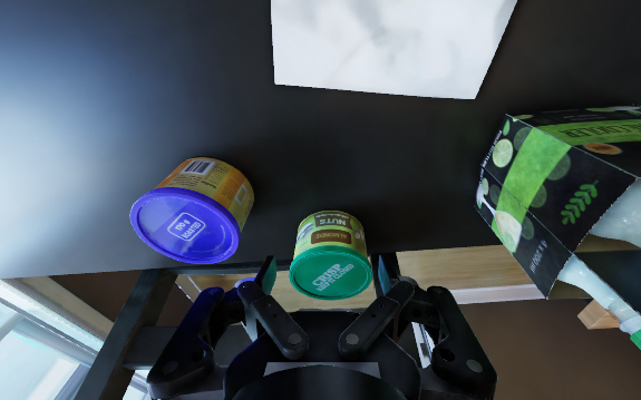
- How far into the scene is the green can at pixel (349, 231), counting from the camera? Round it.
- 0.25m
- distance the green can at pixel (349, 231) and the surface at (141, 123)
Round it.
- 0.22m
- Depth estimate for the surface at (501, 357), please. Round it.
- 1.32m
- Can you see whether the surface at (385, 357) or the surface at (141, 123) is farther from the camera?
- the surface at (141, 123)
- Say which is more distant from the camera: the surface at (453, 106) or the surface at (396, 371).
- the surface at (453, 106)
